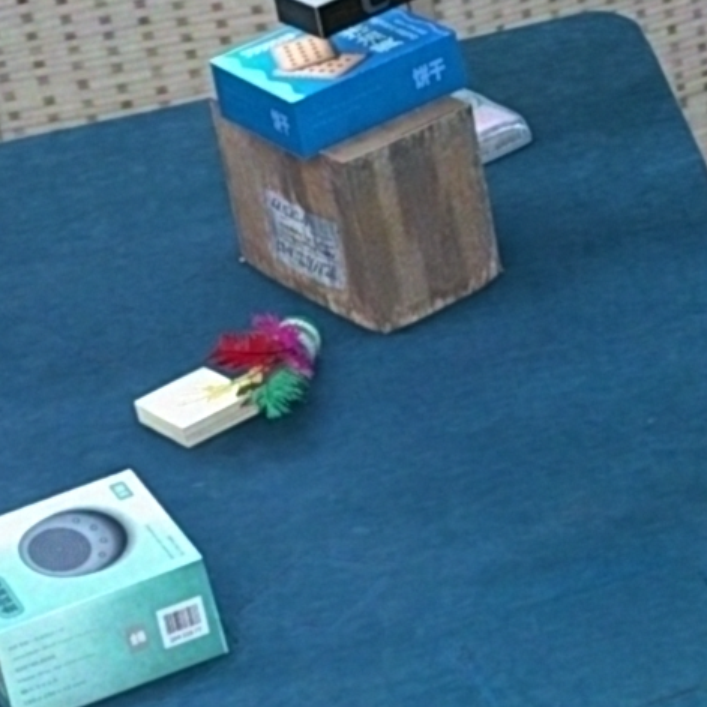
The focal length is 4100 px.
How far is pixel (80, 26) from me, looking through this camera?
Around 4.34 m
Compute the depth of pixel (297, 171) in camera coordinates.
Around 3.40 m
Depth of the cardboard box seen at (398, 210) from the viewer?
Around 3.37 m
Using depth, how far is the blue cookie box seen at (409, 63) from the cardboard box seen at (398, 210)?
Around 0.12 m
How far is the blue cookie box seen at (409, 63) from where the picture was taken?
Around 3.38 m
